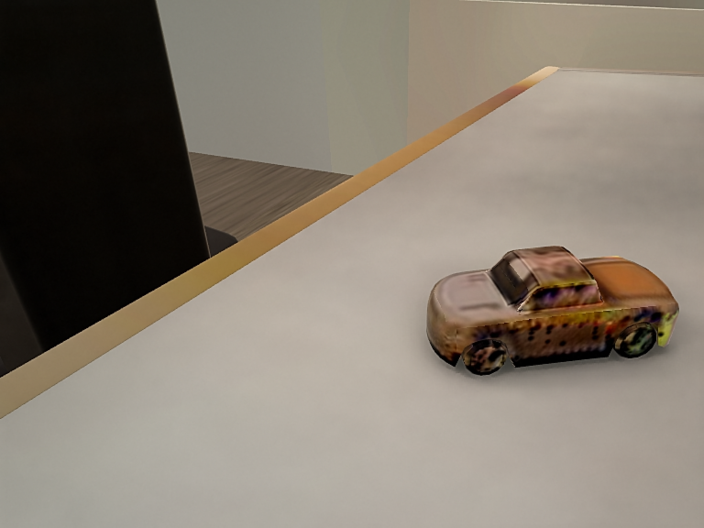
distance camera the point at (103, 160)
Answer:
It's roughly 353 mm from the lens.
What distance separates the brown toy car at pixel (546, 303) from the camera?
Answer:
Roughly 130 mm from the viewpoint.
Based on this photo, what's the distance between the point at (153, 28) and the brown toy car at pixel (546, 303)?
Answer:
roughly 340 mm
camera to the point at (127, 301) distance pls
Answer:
Roughly 396 mm from the viewpoint.
